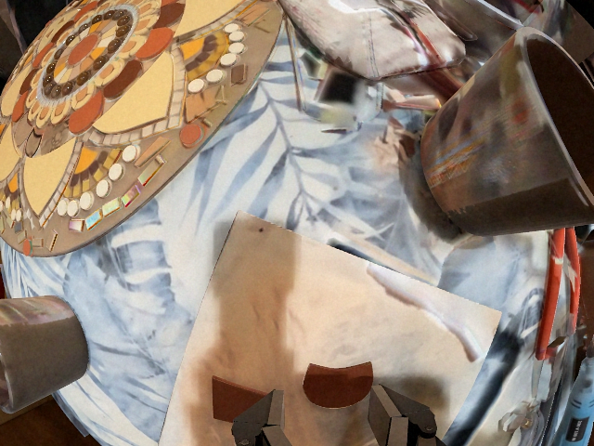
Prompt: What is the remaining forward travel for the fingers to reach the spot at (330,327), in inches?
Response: 0.8 inches

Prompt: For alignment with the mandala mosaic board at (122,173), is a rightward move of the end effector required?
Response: no

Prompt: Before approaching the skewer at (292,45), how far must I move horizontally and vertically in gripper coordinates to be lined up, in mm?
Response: left: 22 millimetres and up: 269 millimetres

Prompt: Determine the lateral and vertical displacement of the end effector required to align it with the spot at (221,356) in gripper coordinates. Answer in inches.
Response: left: 2.7 inches and up: 1.0 inches

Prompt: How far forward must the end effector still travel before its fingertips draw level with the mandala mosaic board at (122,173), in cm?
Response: 1.9 centimetres

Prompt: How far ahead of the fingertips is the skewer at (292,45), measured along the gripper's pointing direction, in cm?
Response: 2.3 centimetres

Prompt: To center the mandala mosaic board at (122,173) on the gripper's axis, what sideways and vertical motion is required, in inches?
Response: left: 6.1 inches and up: 6.0 inches

